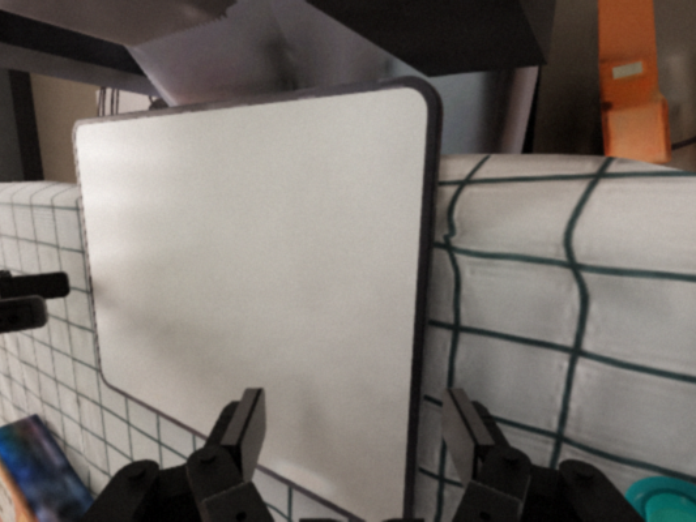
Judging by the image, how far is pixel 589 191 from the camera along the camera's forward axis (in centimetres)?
15.9

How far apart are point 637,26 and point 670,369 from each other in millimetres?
737

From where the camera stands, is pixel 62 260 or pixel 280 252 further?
pixel 62 260

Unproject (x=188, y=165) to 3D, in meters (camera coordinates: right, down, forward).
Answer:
(-0.099, -0.059, 0.243)

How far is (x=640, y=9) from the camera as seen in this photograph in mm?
633

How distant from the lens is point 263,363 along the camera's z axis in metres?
0.236

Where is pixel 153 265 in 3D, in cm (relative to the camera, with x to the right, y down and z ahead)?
(-13.9, 0.3, 28.1)

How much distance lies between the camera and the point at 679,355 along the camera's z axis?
135 millimetres

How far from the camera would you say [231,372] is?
253 mm

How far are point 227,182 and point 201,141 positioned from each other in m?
0.031

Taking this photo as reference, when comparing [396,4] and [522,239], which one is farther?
[396,4]

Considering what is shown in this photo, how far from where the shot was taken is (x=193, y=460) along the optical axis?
11.5cm

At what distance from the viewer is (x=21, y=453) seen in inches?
16.82

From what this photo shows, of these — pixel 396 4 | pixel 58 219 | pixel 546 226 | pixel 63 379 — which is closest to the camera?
pixel 546 226

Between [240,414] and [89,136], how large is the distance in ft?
0.886

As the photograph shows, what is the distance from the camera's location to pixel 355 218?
186 millimetres

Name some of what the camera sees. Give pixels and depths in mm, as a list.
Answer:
- white dry erase board [253,192]: 218 mm

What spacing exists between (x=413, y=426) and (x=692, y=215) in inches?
5.43
